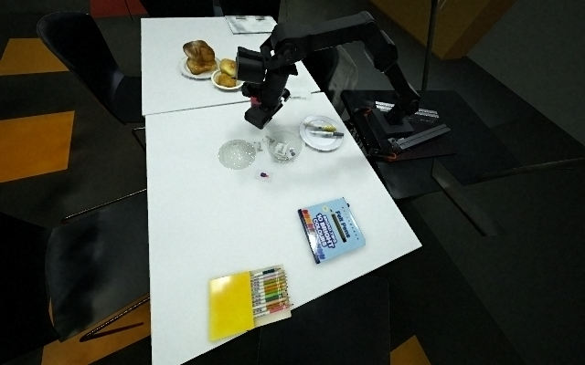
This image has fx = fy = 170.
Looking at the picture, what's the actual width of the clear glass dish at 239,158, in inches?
The clear glass dish at 239,158 has a width of 5.1 in.

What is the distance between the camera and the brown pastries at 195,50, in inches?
The brown pastries at 195,50 has a depth from the camera of 28.0 in.

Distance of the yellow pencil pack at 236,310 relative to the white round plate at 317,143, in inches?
The straight-line distance between the white round plate at 317,143 and the yellow pencil pack at 236,310 is 23.0 in.

